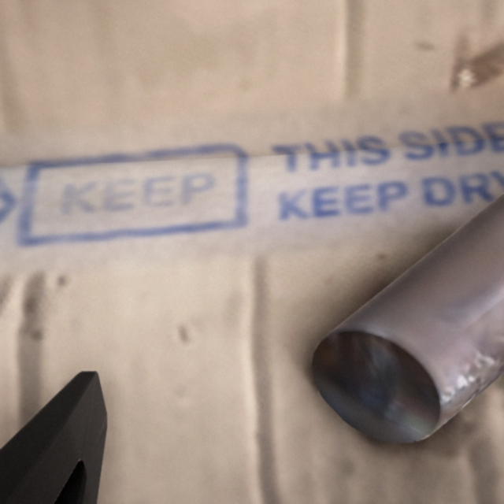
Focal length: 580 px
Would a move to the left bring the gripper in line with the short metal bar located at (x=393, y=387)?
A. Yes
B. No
B
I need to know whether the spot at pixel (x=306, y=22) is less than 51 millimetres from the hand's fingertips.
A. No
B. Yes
A
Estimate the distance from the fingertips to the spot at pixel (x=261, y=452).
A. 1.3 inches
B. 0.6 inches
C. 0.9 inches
A
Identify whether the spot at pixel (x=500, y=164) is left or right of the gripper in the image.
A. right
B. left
A
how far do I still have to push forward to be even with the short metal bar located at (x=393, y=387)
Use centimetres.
0.6 centimetres
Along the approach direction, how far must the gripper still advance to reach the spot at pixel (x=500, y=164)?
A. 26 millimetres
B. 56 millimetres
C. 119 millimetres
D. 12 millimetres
B
